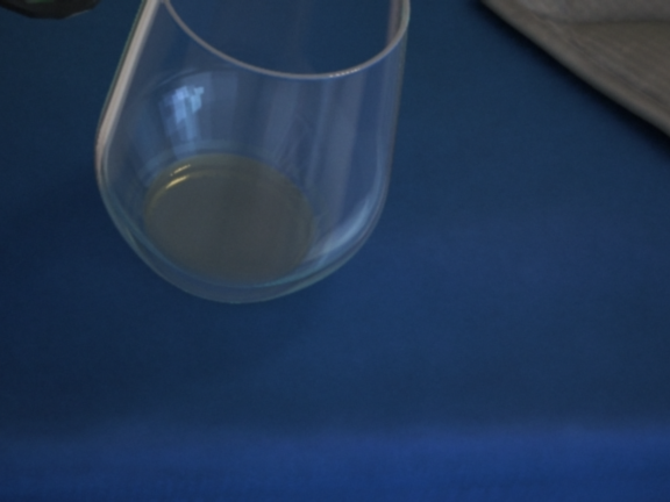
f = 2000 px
Q: Camera-to-clear stemless glass at (254,113) range? Give it in cm. Roughly is fine.
A: around 53 cm
Q: Camera-to-surface at (179,344) range? Give it in cm. Roughly is fine.
A: around 59 cm
Q: I want to know how far the surface at (478,457) is from the camera. Give it in cm. Roughly is fine.
A: around 59 cm
Q: If I'm looking through this camera, how far away is the surface at (207,486)? Give it in cm. Roughly is fine.
A: around 57 cm
Q: What distance is the surface at (411,447) from the camera at? Give it in cm. Roughly is fine.
A: around 59 cm
